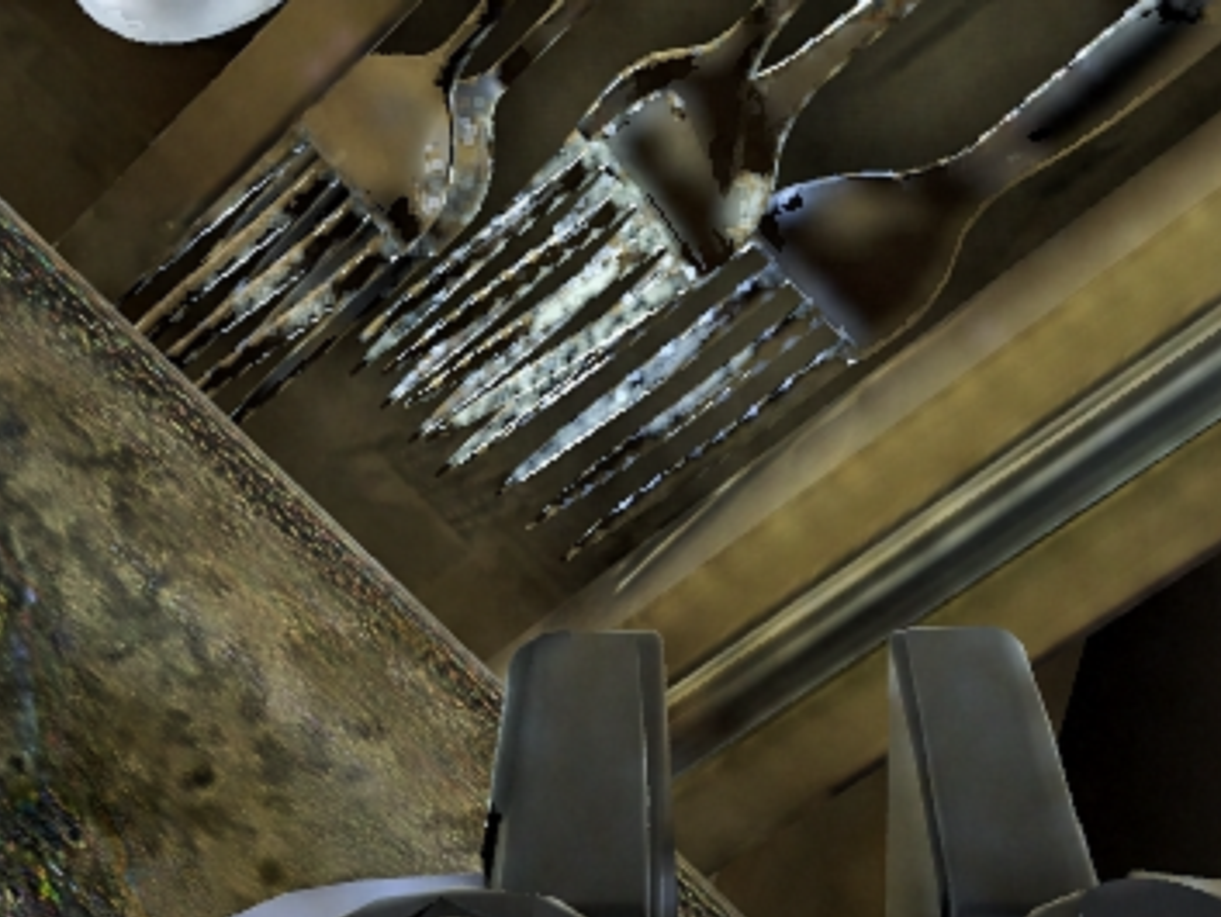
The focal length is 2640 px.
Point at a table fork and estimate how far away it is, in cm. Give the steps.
Position in the image: (873, 282)
Edges: (823, 179), (930, 304)
Size in pixels = √((930 - 823)² + (304 - 179)²) = 165 px
Real size ≈ 2.3 cm
Depth = focal length · real size / size in pixels = 2640 · 2.3 / 165 = 36.8 cm
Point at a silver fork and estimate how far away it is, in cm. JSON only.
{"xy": [710, 81], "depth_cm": 34.2}
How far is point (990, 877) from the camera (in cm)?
10.6
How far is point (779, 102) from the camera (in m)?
0.337
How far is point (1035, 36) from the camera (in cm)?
34.0
